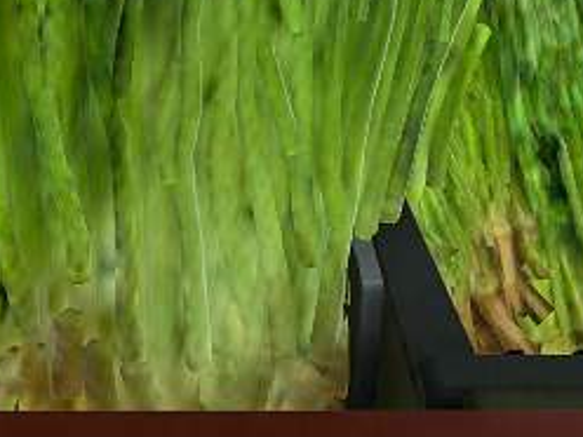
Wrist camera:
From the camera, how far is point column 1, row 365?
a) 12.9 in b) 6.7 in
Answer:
b) 6.7 in
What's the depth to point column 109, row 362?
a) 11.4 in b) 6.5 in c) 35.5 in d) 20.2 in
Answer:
b) 6.5 in
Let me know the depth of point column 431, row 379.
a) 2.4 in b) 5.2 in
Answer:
b) 5.2 in
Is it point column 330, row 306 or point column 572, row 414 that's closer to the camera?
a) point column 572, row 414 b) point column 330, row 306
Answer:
a) point column 572, row 414
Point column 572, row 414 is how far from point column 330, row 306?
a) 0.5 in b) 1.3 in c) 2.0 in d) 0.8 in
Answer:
c) 2.0 in
